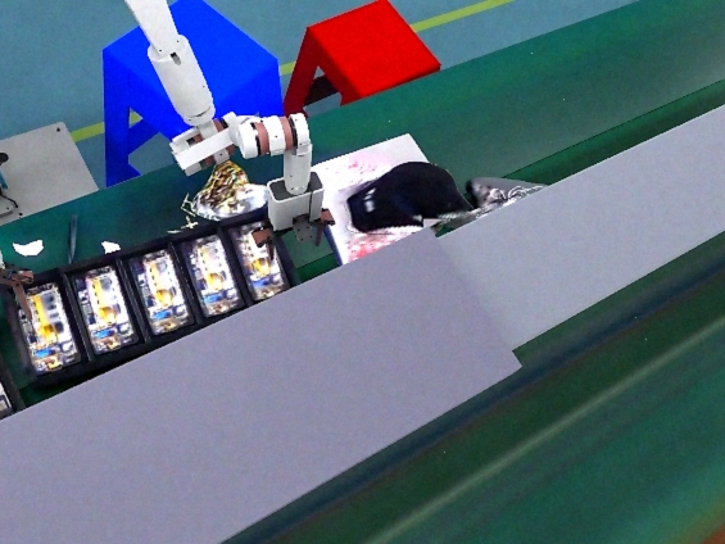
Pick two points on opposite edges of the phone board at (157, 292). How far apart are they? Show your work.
Physical size ~ 7.5 cm
Opposite edges: (141, 298), (182, 284)
Size in pixels = sqrt((182 - 141)**2 + (298 - 284)**2) = 43 px
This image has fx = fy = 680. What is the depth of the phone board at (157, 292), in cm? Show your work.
Depth = focal length * physical size / size in pixels = 680 * 7.5 / 43 = 118.6 cm
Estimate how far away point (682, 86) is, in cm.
175.5
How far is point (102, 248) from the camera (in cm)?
127.0
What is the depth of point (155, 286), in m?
1.220
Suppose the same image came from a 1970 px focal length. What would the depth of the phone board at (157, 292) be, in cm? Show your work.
Depth = focal length * physical size / size in pixels = 1970 * 7.5 / 43 = 343.6 cm
